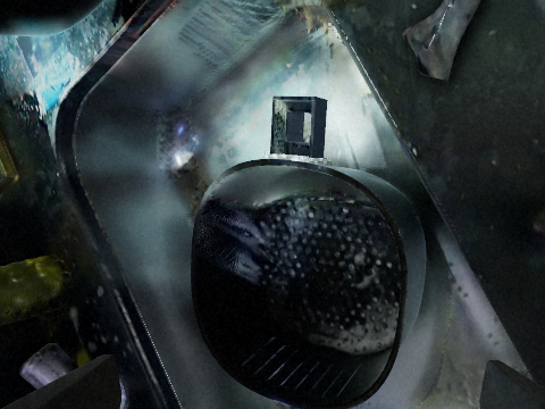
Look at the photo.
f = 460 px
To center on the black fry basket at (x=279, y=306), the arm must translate left.
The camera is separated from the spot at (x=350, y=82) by 46.2 cm.
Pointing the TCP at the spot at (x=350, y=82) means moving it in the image up.
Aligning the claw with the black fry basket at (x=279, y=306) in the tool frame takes 3.6 cm to the left and 22.0 cm down.
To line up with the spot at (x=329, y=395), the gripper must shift right.
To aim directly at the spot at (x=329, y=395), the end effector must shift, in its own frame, down.
